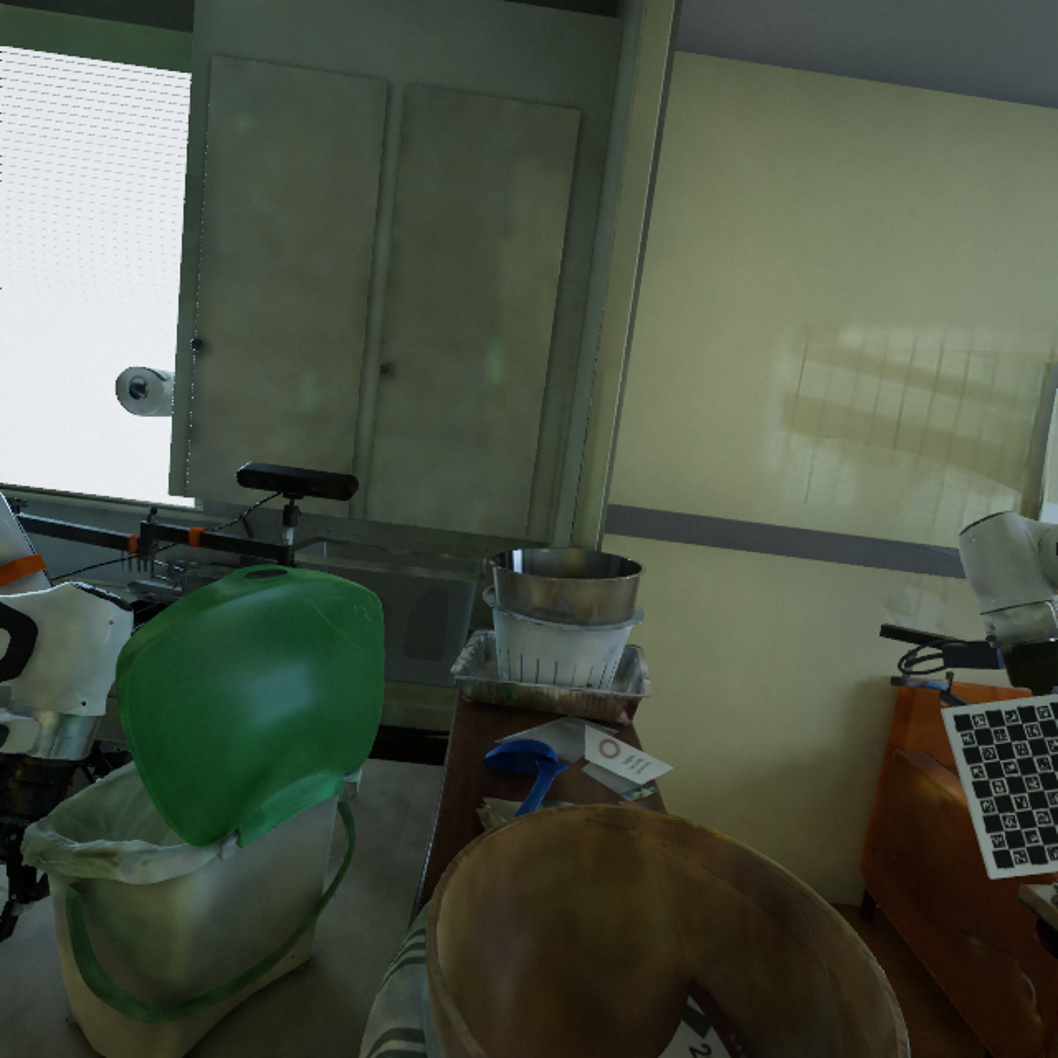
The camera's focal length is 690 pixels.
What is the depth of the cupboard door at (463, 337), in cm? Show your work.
True size ≈ 97.1 cm
Edges: (440, 528), (494, 97)
Apparent size = √((494 − 440)² + (528 − 97)²) = 434 px
Depth = focal length × true size ÷ apparent size = 690 × 97.1 ÷ 434 = 154.4 cm
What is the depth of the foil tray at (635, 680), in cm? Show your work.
True size ≈ 26.9 cm
Edges: (461, 688), (638, 707)
Apparent size = √((638 − 461)² + (707 − 688)²) = 178 px
Depth = focal length × true size ÷ apparent size = 690 × 26.9 ÷ 178 = 104.3 cm
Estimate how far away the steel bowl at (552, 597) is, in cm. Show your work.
True size ≈ 22.3 cm
Edges: (494, 579), (638, 592)
Apparent size = √((638 − 494)² + (592 − 579)²) = 145 px
Depth = focal length × true size ÷ apparent size = 690 × 22.3 ÷ 145 = 106.1 cm
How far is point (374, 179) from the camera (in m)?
1.537
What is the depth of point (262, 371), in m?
1.594
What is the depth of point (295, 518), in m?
0.998
